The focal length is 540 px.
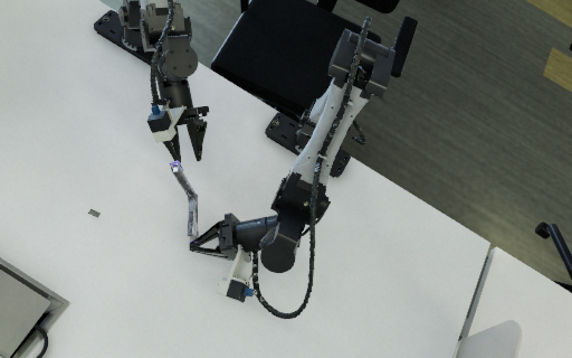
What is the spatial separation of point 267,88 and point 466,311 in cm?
87.1

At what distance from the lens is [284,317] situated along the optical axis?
35.93 inches

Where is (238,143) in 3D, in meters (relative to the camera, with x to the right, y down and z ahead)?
(-0.106, -0.079, 1.216)

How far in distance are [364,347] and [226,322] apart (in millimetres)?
278

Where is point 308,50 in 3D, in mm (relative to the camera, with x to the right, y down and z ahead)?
(75, -418, 1776)

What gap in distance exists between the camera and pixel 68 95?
1160mm

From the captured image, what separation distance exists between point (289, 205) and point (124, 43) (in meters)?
0.598

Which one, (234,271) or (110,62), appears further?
(110,62)

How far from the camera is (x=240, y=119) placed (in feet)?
4.098

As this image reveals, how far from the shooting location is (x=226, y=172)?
1.172 metres

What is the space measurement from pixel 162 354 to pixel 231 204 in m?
0.329

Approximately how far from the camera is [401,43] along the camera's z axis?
1651mm

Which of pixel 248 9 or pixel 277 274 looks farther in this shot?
pixel 248 9

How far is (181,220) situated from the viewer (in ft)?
3.584

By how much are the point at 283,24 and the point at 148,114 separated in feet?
2.545

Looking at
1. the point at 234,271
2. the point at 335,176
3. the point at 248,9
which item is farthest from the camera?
the point at 248,9

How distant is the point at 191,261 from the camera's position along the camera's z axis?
1.058 metres

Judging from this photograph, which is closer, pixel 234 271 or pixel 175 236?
pixel 234 271

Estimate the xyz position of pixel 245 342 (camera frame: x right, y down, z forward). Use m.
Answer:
(-0.076, 0.304, 1.011)

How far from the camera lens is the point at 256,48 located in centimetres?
172.1

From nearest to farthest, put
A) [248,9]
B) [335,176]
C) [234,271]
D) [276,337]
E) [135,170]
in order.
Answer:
[234,271]
[276,337]
[135,170]
[335,176]
[248,9]

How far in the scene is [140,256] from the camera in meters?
1.036

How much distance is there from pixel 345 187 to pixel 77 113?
0.602 metres
